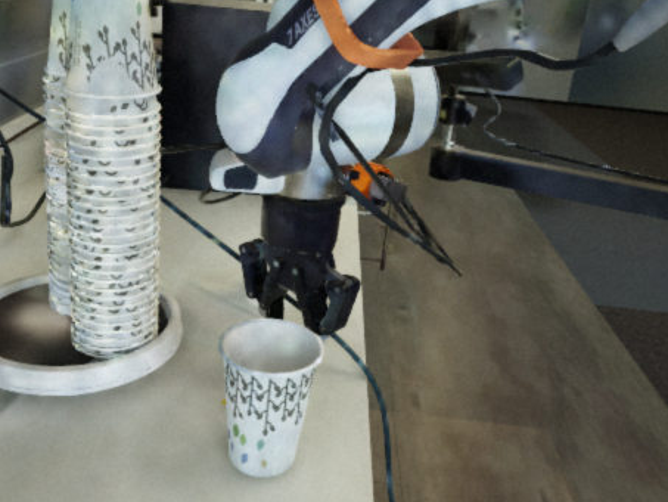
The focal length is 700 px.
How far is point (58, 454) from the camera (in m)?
0.60
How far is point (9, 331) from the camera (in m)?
0.73
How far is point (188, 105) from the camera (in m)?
1.21
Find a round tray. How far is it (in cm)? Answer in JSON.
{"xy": [12, 332], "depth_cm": 72.8}
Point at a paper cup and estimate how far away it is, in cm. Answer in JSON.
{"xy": [267, 396], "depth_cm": 56.0}
